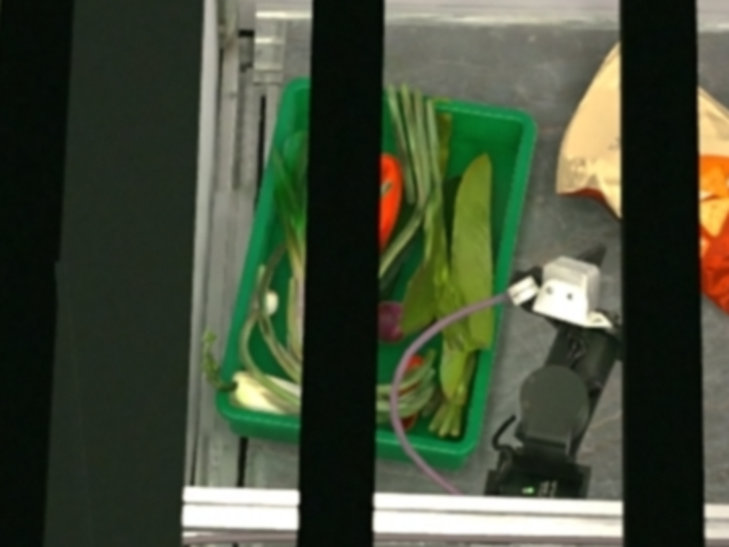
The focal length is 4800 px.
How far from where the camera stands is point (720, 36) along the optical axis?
4704mm

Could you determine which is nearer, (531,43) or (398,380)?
(398,380)

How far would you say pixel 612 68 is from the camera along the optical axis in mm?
4638

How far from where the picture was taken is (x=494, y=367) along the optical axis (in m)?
4.533

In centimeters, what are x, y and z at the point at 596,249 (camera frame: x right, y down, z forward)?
(20.2, -2.1, 417.7)

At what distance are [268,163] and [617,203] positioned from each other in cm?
33.4

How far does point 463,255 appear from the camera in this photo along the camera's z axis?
448.6 cm

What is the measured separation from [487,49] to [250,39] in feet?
0.771

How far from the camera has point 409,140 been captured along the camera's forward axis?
4569 mm

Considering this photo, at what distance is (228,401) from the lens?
14.581 ft

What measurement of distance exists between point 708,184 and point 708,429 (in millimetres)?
238

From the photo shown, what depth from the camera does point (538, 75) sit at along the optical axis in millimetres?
4682

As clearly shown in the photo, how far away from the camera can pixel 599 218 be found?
4.609 metres

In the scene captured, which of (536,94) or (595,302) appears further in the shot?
(536,94)

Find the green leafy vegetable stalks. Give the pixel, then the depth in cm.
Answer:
[444,297], 447.5 cm

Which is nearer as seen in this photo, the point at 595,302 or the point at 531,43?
the point at 595,302

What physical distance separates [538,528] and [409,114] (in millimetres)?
1266

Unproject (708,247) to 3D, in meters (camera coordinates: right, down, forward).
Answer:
(0.326, -0.025, 4.546)
